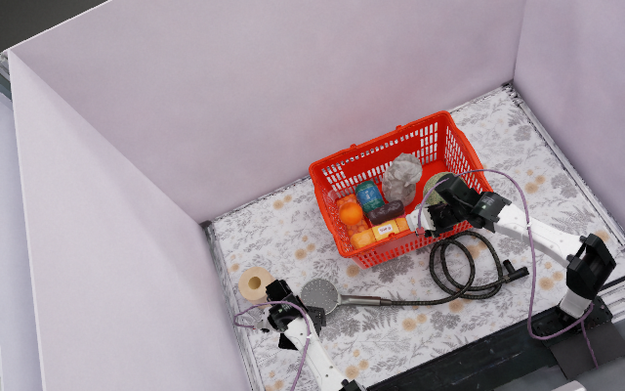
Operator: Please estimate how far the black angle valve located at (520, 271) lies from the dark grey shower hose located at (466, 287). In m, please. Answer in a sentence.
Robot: They're about 0.16 m apart.
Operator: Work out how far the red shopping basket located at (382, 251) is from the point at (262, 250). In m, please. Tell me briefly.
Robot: Approximately 0.44 m.
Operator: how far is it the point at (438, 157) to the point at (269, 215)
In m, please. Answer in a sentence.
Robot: My estimate is 0.60 m.
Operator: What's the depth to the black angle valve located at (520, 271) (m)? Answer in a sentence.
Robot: Its depth is about 1.54 m.
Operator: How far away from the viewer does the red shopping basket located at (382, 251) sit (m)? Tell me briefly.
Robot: 1.56 m or so.
